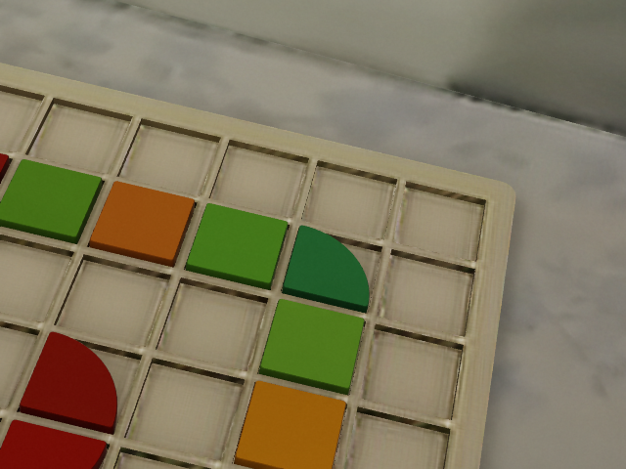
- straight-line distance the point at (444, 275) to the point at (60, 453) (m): 0.13
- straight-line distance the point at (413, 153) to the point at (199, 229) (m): 0.08
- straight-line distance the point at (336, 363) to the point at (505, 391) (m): 0.05
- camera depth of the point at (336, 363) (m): 0.36
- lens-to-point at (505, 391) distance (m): 0.37
